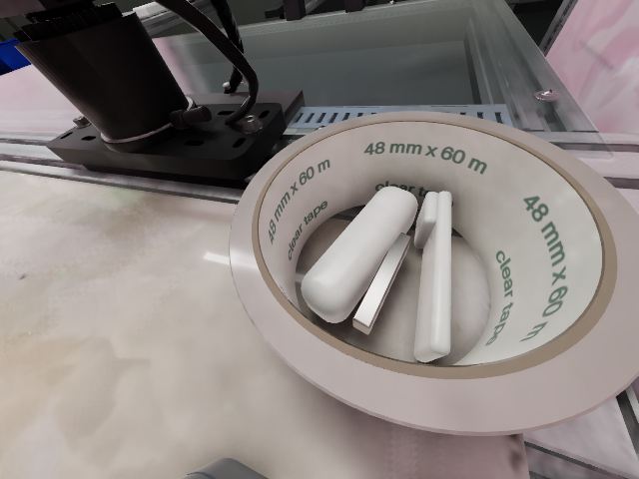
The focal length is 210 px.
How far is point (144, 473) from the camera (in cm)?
6.4
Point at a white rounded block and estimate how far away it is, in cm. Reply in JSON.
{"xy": [346, 264], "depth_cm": 7.1}
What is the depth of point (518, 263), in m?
0.066
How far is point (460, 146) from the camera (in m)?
0.074
